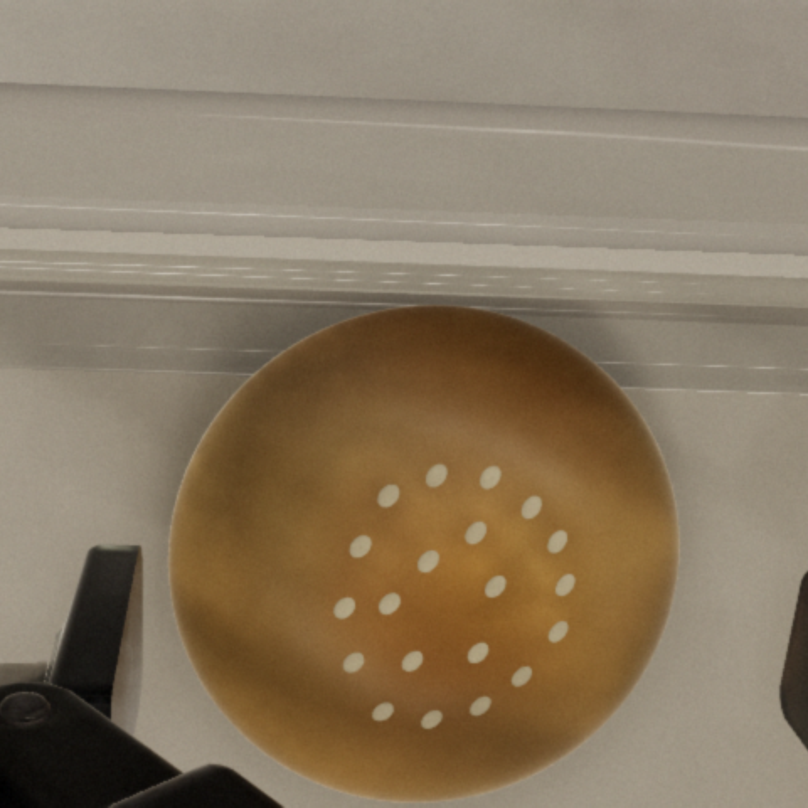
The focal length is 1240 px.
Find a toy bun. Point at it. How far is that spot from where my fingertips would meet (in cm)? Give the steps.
Where the fingertips would meet: at (455, 574), depth ≈ 17.5 cm
Toy bun: at (335, 596), depth ≈ 15.9 cm
Forward = object depth − fingertip depth = 15.9 − 17.5 = -1.6 cm
Right of the fingertips ≈ -1.7 cm
Down from the fingertips ≈ 0.1 cm
Straight-line distance = √(forward² + right² + down²) = √((-1.6)² + (-1.7)² + 0.1²) = 2.3 cm
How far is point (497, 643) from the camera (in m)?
0.16
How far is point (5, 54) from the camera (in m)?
0.17
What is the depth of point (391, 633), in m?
0.16
